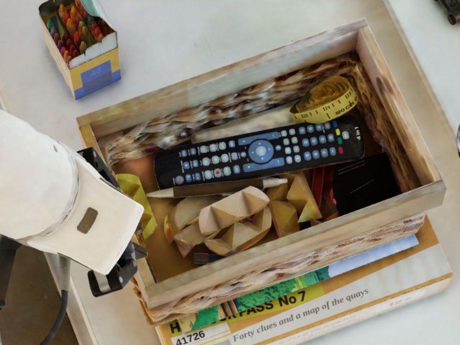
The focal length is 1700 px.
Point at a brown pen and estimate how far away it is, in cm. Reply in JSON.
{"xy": [222, 190], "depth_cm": 168.6}
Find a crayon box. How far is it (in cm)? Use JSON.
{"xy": [82, 44], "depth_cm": 173.7}
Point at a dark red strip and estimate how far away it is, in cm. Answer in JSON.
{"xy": [315, 191], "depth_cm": 170.5}
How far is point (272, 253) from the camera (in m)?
1.59
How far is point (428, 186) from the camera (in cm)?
159.9
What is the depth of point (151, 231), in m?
1.68
